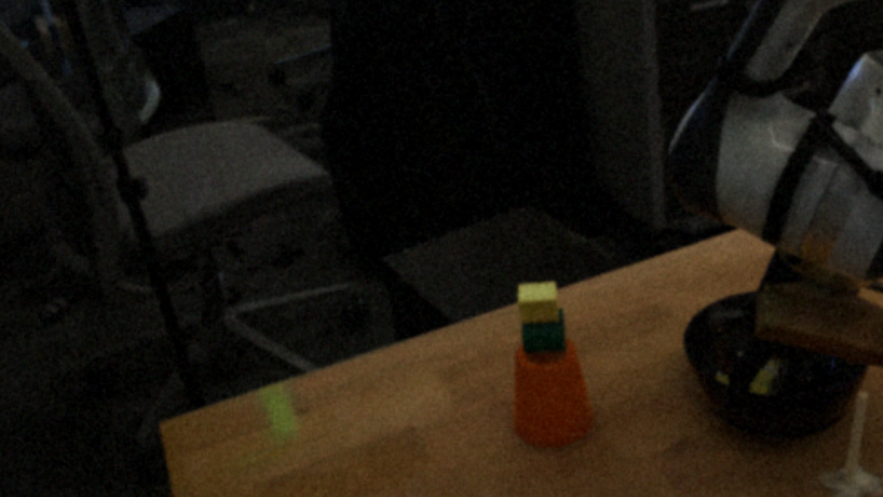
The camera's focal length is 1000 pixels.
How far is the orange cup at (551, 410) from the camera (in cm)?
95.7
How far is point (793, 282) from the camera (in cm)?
79.9
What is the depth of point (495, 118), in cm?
259.8
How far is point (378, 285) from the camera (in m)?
2.73
